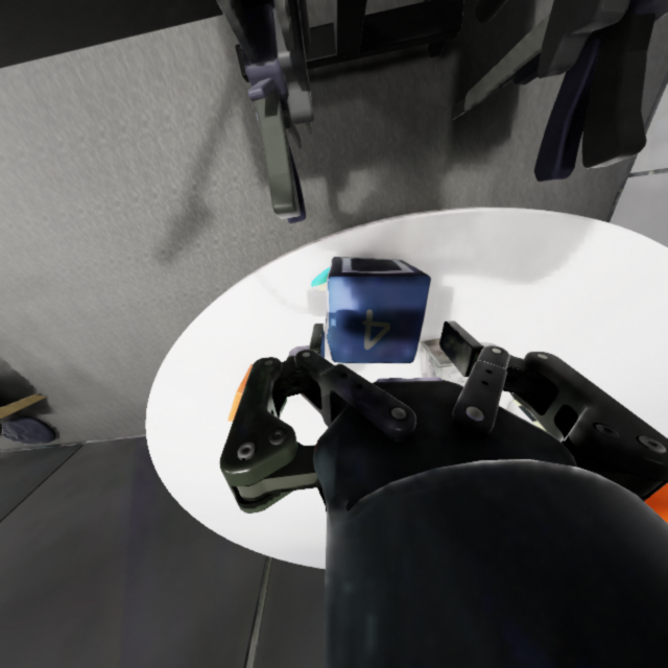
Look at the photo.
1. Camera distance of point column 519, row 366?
4.3 inches
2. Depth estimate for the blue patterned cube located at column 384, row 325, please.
6.9 inches
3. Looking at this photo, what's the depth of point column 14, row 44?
4.6 inches
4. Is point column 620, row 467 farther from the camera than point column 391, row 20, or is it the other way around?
Point column 391, row 20
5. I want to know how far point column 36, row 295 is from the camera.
40.6 inches
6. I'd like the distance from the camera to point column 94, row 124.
28.9 inches
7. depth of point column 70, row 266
37.9 inches
